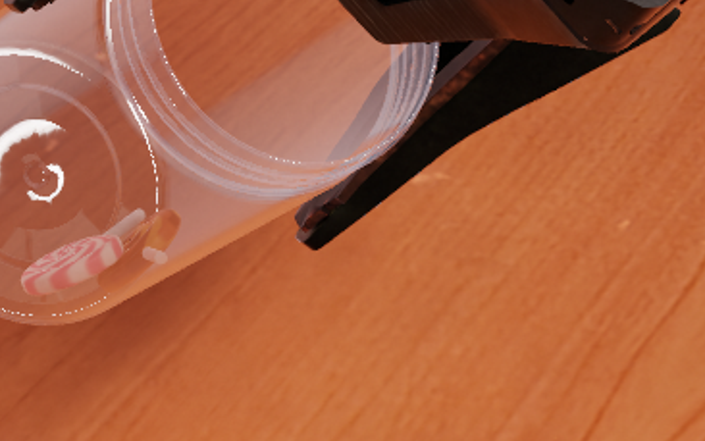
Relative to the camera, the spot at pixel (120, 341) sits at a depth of 84.1 centimetres.
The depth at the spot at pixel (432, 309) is 85.6 centimetres.
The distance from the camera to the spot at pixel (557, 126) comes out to 90.9 centimetres.
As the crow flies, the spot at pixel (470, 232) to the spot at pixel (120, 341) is 8.7 centimetres.
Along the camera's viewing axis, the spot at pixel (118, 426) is 82.0 centimetres out.
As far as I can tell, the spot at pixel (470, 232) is 87.7 centimetres from the camera.
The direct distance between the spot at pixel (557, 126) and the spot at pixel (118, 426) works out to 14.6 centimetres.
